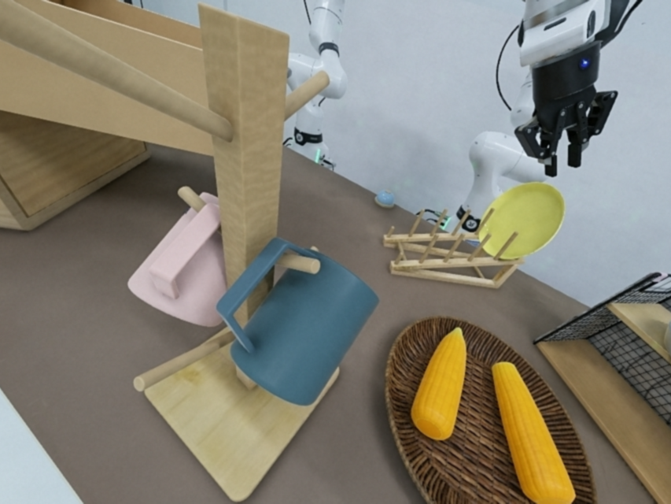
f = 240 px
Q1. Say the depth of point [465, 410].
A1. About 316 millimetres.

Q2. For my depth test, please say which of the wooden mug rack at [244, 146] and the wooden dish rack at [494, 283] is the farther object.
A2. The more distant is the wooden dish rack.

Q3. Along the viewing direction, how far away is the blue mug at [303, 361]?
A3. The depth is 158 millimetres.

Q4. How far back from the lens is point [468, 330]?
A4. It's about 405 millimetres away.

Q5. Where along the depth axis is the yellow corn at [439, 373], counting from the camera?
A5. Maybe 301 millimetres.

